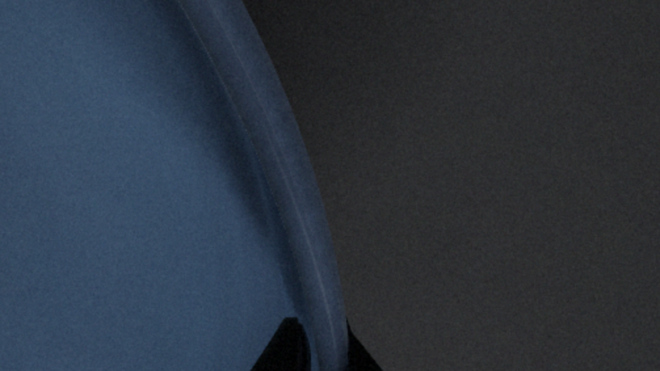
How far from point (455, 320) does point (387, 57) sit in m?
0.072

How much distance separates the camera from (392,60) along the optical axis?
0.166 meters

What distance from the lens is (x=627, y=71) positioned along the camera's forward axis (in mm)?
151

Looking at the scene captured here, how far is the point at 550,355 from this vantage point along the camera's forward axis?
0.189m

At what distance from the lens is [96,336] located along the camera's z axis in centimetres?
12.5

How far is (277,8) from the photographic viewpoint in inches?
6.67

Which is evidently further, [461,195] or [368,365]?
[461,195]

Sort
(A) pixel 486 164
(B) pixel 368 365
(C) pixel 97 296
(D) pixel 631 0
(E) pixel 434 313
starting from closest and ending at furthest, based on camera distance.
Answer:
(B) pixel 368 365
(C) pixel 97 296
(D) pixel 631 0
(A) pixel 486 164
(E) pixel 434 313

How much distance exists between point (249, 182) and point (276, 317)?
2.1 cm

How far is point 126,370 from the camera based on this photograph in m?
0.127

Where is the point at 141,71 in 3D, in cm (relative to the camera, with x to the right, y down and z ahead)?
(-2.4, -1.5, 9.6)

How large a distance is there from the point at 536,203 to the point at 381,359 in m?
0.067

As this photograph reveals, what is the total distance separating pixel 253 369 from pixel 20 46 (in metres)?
0.056

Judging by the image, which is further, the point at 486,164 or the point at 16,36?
the point at 486,164

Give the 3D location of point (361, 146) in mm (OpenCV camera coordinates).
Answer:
(7, -9, 179)

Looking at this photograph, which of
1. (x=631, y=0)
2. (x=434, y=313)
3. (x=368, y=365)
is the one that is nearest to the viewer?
(x=368, y=365)

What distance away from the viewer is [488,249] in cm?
18.1

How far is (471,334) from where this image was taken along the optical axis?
19.4 cm

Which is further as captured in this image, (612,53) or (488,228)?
(488,228)

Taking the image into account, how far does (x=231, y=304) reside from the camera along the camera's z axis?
0.361 ft

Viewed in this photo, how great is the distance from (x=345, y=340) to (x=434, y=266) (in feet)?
0.371

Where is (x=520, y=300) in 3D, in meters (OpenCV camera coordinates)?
(0.047, 0.028, 0.184)

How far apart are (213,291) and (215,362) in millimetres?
14
